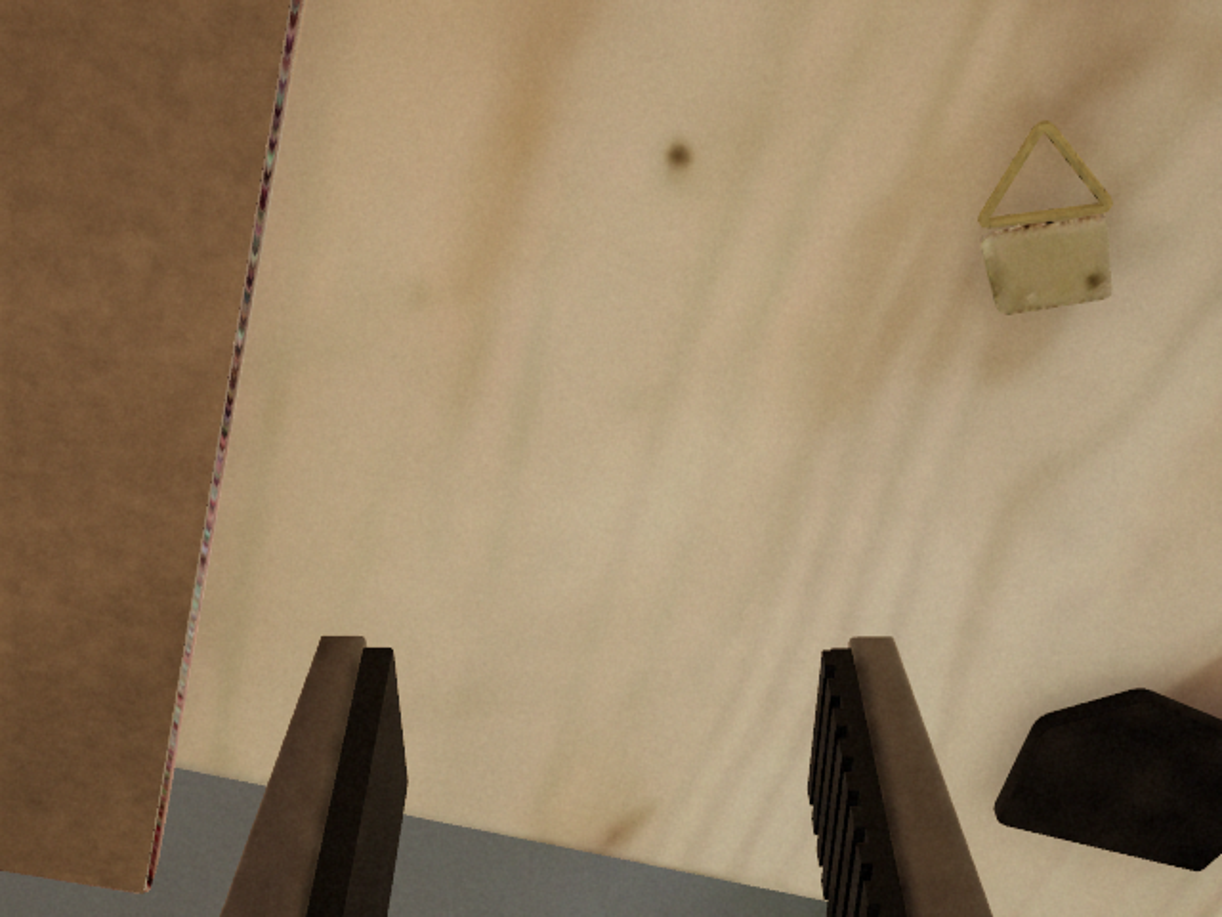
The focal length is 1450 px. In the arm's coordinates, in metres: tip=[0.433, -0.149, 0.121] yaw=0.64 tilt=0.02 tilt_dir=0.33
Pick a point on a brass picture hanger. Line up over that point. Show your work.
Brass picture hanger: at (1039, 276)
Going straight down, the gripper lands at: (599, 379)
Offset right in the picture ≈ 0.061 m
Offset up in the picture ≈ 0.017 m
Picture right, in the arm's axes = (cos(yaw), sin(yaw)) = (cos(0.64), sin(0.64)) = (0.802, 0.597)
Picture up, in the arm's axes = (-sin(yaw), cos(yaw)) = (-0.597, 0.802)
Move = offset right * picture right + offset up * picture up = 0.061 * (0.802, 0.597) + 0.017 * (-0.597, 0.802) = (0.039, 0.050) m
Goal = tip + move = (0.433, -0.149) + (0.039, 0.050) = (0.472, -0.099) m
Distance to move = sqrt(0.039^2 + 0.050^2) = 0.063 m
Lined up before the move (within 0.02 m)? 0.063 >= 0.02, so no
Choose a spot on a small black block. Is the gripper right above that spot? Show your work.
Small black block: at (1077, 774)
Going straight down, the gripper lands at: (599, 379)
Offset right in the picture ≈ 0.082 m
Offset up in the picture ≈ -0.077 m
Picture right, in the arm's axes = (cos(yaw), sin(yaw)) = (cos(0.64), sin(0.64)) = (0.802, 0.597)
Picture up, in the arm's axes = (-sin(yaw), cos(yaw)) = (-0.597, 0.802)
Move = offset right * picture right + offset up * picture up = 0.082 * (0.802, 0.597) + (-0.077) * (-0.597, 0.802) = (0.112, -0.013) m
Goal = tip + move = (0.433, -0.149) + (0.112, -0.013) = (0.545, -0.162) m
Distance to move = sqrt(0.112^2 + (-0.013)^2) = 0.113 m
Lined up (within 0.02 m)? 0.113 >= 0.02, so no
